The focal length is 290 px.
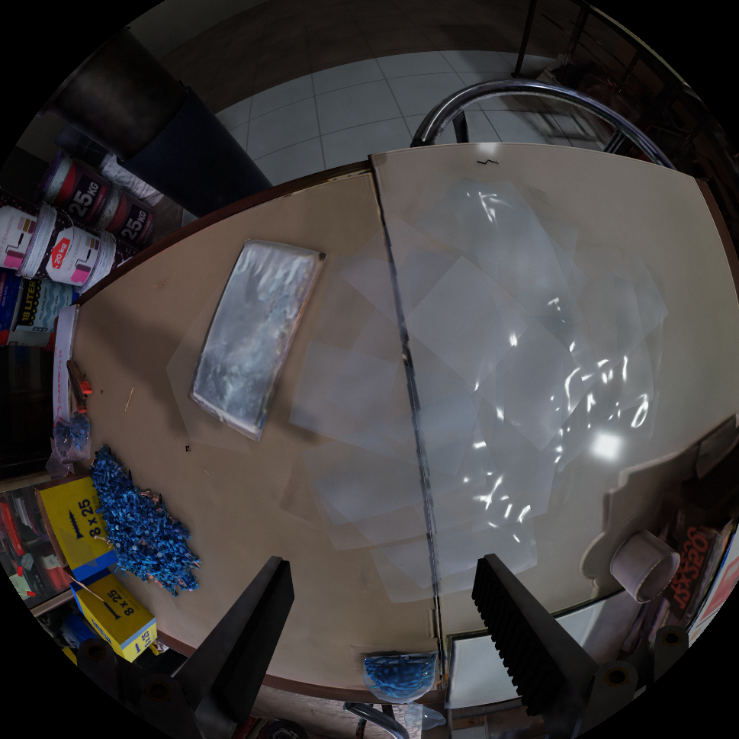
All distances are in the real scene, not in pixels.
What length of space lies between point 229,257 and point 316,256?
3.82 inches

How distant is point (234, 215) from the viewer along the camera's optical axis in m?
0.25

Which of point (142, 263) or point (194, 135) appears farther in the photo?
point (194, 135)

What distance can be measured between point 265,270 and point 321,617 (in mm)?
348

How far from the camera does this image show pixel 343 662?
0.22 meters

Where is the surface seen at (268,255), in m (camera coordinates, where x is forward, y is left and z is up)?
(0.233, 0.089, 0.100)

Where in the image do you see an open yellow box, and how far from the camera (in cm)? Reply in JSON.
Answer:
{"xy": [78, 509], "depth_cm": 23.5}

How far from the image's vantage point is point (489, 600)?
0.07 metres

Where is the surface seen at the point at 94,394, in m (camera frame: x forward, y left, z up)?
(0.286, 0.398, -0.037)

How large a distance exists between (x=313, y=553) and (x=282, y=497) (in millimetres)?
61

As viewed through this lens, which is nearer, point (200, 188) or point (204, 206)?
point (200, 188)

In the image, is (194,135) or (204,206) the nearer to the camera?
(194,135)

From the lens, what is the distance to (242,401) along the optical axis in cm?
23.2

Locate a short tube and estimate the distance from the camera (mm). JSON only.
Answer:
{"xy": [628, 561], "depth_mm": 152}

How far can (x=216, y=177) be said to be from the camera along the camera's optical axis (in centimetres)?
39.9

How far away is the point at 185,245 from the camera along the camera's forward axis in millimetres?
259

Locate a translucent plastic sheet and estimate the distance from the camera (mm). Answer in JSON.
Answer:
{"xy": [464, 311], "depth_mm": 192}

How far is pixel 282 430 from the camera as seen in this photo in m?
0.23

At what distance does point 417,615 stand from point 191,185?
2.280 feet

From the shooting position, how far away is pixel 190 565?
0.25m
